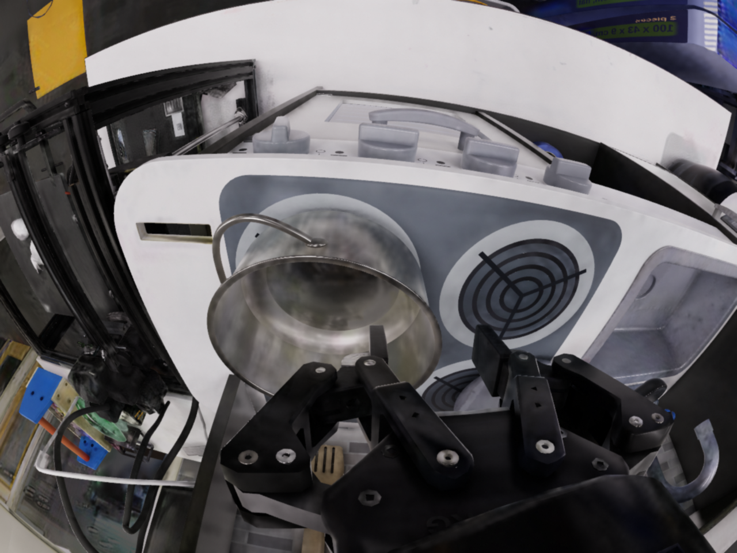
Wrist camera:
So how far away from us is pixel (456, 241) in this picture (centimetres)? Looks like 18.1 centimetres.
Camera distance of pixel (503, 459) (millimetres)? I'd estimate 70 millimetres.
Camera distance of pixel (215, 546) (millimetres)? Its depth is about 178 millimetres.
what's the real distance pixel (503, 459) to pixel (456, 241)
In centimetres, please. Roughly 13.1 centimetres.
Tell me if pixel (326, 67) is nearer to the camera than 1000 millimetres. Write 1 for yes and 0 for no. 1
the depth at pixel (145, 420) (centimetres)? 48.7 centimetres, roughly.
